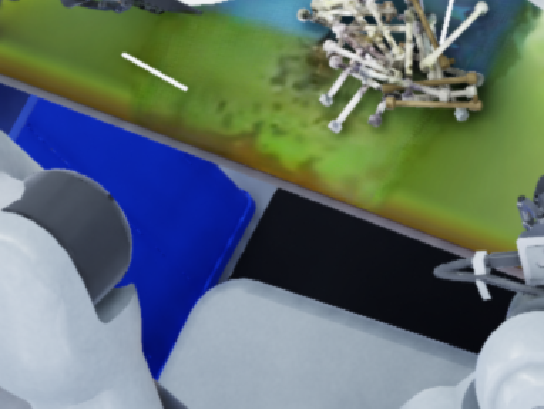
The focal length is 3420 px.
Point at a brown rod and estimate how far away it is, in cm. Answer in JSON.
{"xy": [443, 93], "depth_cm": 292.1}
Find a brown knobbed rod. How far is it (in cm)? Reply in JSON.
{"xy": [456, 104], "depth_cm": 293.0}
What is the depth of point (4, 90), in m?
3.54
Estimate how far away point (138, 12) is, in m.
3.10
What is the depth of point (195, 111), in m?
3.04
